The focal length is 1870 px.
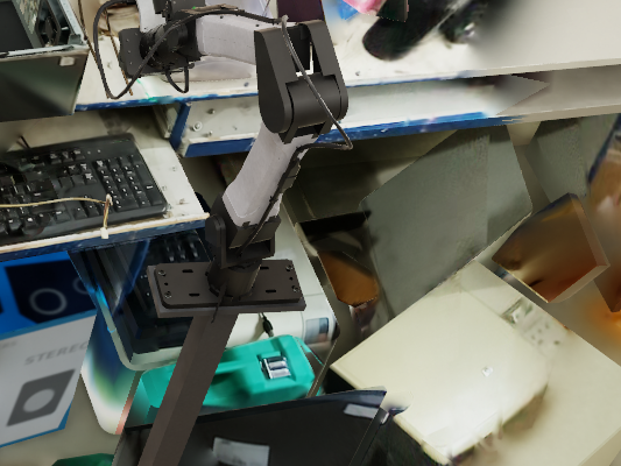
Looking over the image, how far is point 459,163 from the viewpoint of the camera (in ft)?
12.383

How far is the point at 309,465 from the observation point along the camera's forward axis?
3.248m

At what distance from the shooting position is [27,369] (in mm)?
3120

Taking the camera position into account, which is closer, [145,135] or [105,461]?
[145,135]

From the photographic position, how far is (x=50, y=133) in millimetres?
2807

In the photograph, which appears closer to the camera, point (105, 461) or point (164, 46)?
point (164, 46)

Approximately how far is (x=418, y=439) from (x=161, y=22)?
968mm

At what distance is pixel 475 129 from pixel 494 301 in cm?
52.7

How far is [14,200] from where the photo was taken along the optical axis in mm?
2680

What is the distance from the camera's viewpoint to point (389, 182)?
3692 mm

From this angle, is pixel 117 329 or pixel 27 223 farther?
pixel 117 329

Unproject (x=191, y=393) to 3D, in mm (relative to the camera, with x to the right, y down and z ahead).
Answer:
(-172, 232, 2709)

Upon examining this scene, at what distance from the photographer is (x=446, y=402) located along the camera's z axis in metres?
3.260

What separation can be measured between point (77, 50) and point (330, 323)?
94.3 centimetres

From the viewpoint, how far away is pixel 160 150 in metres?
2.846

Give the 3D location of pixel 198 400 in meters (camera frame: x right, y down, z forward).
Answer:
(-0.163, 0.244, 2.729)

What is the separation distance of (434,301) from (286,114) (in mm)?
1225
